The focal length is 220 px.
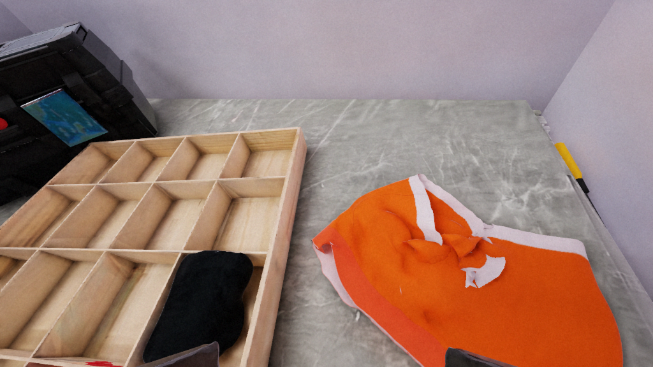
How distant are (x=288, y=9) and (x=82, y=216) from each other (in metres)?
0.480

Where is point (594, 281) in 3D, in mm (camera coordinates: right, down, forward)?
(260, 95, 212)

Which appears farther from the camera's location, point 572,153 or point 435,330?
point 572,153

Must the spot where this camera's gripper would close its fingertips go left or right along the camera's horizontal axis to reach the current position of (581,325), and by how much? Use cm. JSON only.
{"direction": "right", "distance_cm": 22.8}

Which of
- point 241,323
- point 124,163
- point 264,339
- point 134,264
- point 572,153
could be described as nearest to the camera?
point 264,339

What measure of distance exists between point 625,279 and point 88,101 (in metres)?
0.800

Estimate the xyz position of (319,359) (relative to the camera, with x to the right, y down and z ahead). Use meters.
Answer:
(-0.007, 0.177, 0.220)

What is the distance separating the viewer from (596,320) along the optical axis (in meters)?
0.195

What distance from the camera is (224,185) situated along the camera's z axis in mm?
335

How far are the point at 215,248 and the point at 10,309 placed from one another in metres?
0.243

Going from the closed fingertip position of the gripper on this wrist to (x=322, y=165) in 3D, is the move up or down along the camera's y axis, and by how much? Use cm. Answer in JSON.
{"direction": "up", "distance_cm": 8.7}

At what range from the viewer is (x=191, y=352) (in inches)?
2.65

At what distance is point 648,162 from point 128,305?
0.637m

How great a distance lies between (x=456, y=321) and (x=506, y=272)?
0.075m

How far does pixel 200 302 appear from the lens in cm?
22.5

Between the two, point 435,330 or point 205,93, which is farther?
point 205,93

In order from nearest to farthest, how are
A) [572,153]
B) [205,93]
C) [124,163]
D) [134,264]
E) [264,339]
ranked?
[264,339] → [134,264] → [572,153] → [124,163] → [205,93]

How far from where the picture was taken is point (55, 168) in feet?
1.469

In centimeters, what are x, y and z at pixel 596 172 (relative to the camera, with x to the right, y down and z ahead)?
(37.7, -1.5, 30.5)

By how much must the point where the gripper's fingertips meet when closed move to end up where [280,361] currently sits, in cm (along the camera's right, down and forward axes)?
(-4.9, 12.6, 14.6)

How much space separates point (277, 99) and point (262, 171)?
0.246 m

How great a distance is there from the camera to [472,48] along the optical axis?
369 mm

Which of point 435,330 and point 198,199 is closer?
point 435,330

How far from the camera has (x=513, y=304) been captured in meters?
0.216

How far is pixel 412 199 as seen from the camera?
26.8 centimetres

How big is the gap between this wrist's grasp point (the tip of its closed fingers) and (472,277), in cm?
21.2

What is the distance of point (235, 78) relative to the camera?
0.530m
